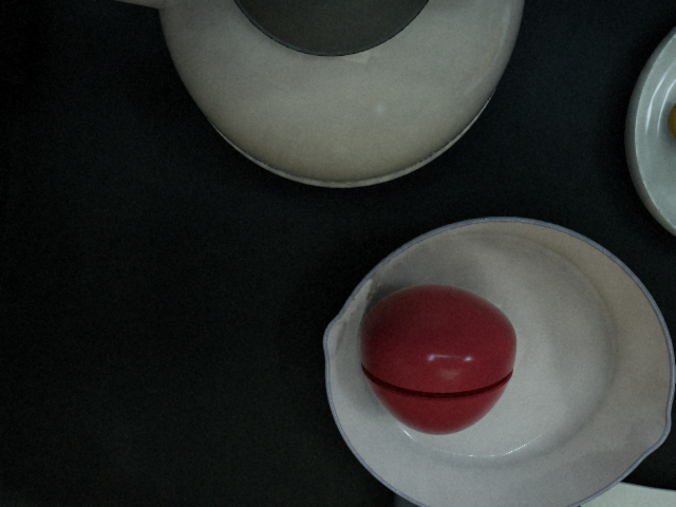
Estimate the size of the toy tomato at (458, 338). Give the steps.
Physical span ≈ 5.1 cm
Opposite edges: (359, 338), (516, 338)
Apparent span = 516 - 359 = 157 px
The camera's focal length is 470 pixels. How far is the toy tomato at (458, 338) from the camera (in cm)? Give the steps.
Depth = focal length * physical span / apparent span = 470 * 5.1 / 157 = 15.3 cm
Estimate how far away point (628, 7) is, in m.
0.177
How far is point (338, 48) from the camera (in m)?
0.116
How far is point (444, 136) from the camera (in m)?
0.149
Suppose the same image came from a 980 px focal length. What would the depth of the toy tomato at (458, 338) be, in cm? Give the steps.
Depth = focal length * physical span / apparent span = 980 * 5.1 / 157 = 31.8 cm
